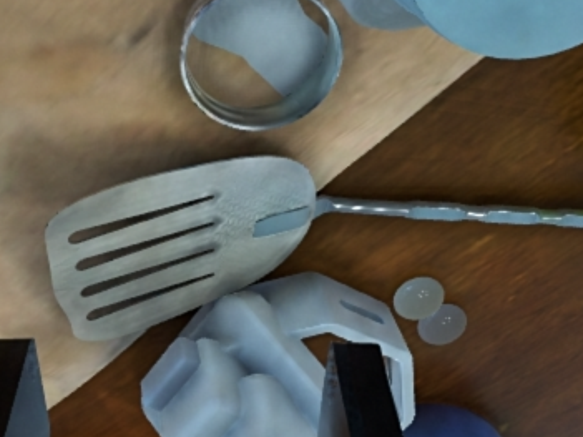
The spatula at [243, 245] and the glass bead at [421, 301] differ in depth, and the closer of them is the spatula.
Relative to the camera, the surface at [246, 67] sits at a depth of 22.2 centimetres.
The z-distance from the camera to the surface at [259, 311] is 25.9 centimetres.
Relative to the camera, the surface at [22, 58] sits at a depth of 20.4 centimetres.
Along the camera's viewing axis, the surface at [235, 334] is 25.8 centimetres out.
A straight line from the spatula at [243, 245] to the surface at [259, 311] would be 2.4 centimetres long.
